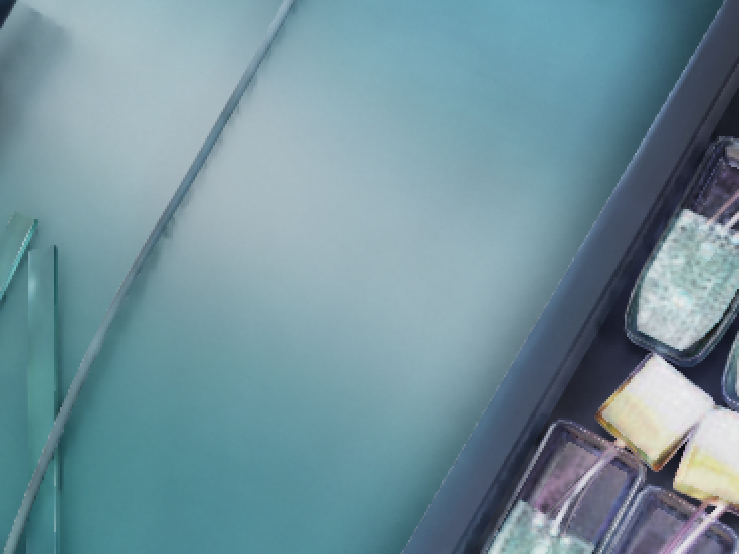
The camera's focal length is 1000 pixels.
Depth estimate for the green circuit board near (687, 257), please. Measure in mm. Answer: 195 mm
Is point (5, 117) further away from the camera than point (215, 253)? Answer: Yep
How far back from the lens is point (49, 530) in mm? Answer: 243 mm
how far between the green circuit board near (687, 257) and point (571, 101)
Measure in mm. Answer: 56 mm
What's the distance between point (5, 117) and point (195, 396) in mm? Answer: 109 mm
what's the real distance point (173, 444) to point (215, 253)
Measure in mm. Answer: 48 mm
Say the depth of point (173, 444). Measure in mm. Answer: 241 mm
